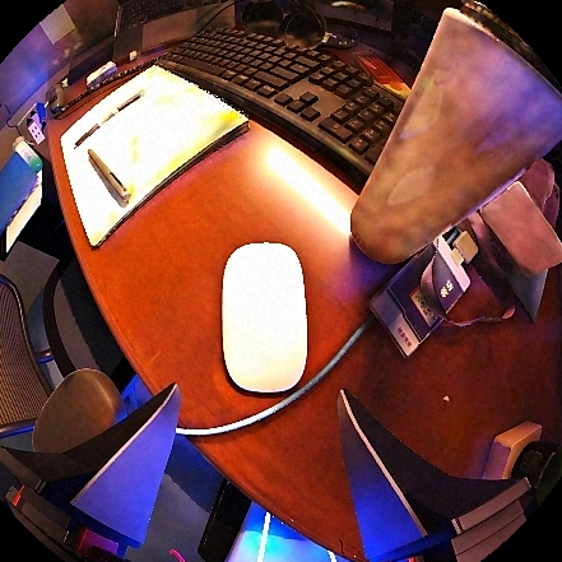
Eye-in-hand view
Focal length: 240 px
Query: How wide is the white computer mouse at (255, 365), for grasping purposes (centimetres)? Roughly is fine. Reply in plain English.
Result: The white computer mouse at (255, 365) is approximately 6 centimetres in width.
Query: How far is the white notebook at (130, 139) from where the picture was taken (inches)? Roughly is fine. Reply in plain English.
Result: The estimated depth of the white notebook at (130, 139) from the camera is 9 inches.
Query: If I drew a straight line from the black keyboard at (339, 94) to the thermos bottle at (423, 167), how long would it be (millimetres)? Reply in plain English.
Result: The black keyboard at (339, 94) and the thermos bottle at (423, 167) are 193 millimetres apart.
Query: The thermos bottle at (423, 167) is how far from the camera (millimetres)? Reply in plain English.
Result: The thermos bottle at (423, 167) is at a depth of 82 millimetres.
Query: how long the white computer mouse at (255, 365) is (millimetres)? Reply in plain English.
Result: The actual length of the white computer mouse at (255, 365) is close to 112 millimetres.
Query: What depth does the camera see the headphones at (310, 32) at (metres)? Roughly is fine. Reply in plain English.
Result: The camera sees the headphones at (310, 32) at a depth of 0.23 metres.
